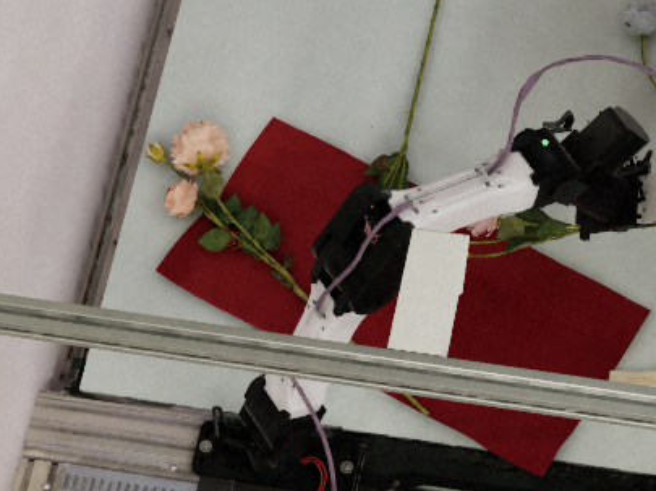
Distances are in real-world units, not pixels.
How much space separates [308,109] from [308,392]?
1.719ft

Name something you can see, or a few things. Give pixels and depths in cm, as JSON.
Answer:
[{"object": "pink flower", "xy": [532, 234], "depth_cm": 428.1}, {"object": "orange flower", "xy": [195, 146], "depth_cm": 440.2}]

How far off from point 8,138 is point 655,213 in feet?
2.470

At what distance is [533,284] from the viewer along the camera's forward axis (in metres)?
4.323

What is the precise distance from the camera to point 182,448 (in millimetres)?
4270

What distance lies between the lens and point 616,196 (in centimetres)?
411.5

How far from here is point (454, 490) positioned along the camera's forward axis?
420.4 centimetres

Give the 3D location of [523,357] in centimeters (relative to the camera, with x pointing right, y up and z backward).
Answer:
(23.7, -13.5, -427.9)

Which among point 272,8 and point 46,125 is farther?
point 272,8

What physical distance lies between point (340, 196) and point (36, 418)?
1.549 feet

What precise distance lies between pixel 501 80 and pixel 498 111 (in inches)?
1.77

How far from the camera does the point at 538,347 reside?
14.052 feet

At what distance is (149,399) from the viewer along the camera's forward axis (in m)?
4.312

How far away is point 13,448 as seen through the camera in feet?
13.992

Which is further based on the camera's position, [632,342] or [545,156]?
[632,342]

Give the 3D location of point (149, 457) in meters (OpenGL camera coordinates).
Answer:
(-0.215, -0.257, -4.269)

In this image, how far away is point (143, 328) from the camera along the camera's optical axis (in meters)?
3.244

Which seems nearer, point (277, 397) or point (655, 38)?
point (277, 397)
